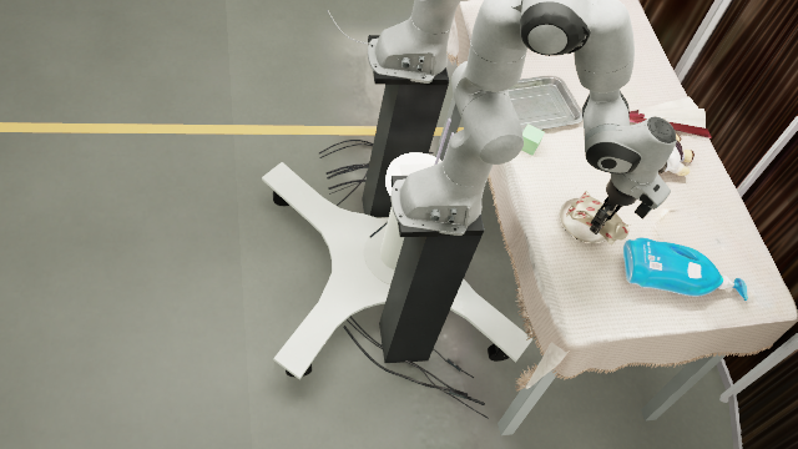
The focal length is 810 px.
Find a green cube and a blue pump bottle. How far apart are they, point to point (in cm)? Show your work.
Green cube: at (531, 137), depth ≈ 210.7 cm
Blue pump bottle: at (698, 278), depth ≈ 190.4 cm
Difference in the image plane ≈ 50.2 cm
Depth difference = 210.7 − 190.4 = 20.3 cm
Straight-line distance = √(difference in the image plane² + depth difference²) = √(50.2² + 20.3²) = 54.1 cm
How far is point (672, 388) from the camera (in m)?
2.398
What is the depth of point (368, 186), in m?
2.755
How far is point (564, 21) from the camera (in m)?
1.364
